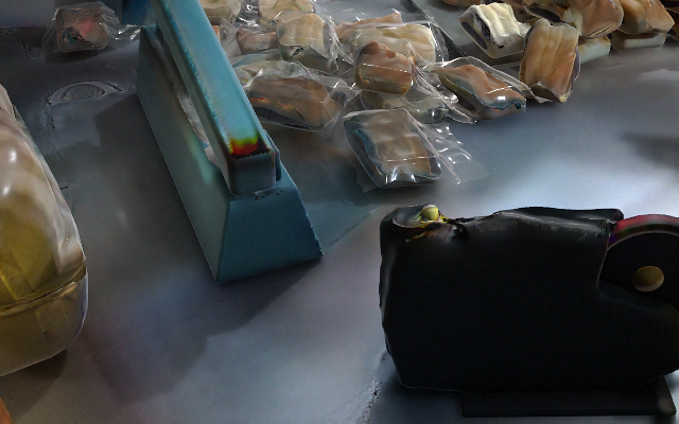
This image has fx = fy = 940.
Tell me the distance between the camera and the spot at pixel column 392, row 0. Use a full sentence.

Relative to the camera, the spot at pixel column 392, row 0 sits at a depth of 136.0cm.

Estimate how far from the lens the bagged bun at column 298, row 94 is. Use a full sentence.

The depth of the bagged bun at column 298, row 94 is 101.4cm.

What depth would a depth sensor at the camera report for the black tape dispenser at column 571, row 274? Use a full sentence.

From where the picture was taken, the black tape dispenser at column 571, row 274 is about 63.1cm away.

What is the range offset of the pale filled bun at column 489, row 30 behind the blue bag sealer at column 260, row 227? Use a full sentence.

The depth gap between the blue bag sealer at column 260, row 227 and the farther pale filled bun at column 489, row 30 is 32.1cm.

How far is the spot at pixel column 580, row 43 from me, looking through this camera? Use a full sentence.

The depth of the spot at pixel column 580, row 43 is 113.4cm.

Roughly how far is the black tape dispenser at column 571, row 274 from the blue bag sealer at column 260, row 227 in the actual scene? Use a full sentence.

The Euclidean distance from the black tape dispenser at column 571, row 274 to the blue bag sealer at column 260, row 227 measures 28.7cm.

Estimate the distance from the camera to the spot at pixel column 244, row 386. Use a full sentence.

The distance from the camera to the spot at pixel column 244, row 386 is 72.2cm.

Calculate the distance from the bagged bun at column 298, row 94 to the pale filled bun at column 489, row 30. Use a full sentence.

The distance from the bagged bun at column 298, row 94 to the pale filled bun at column 489, row 30 is 26.9cm.

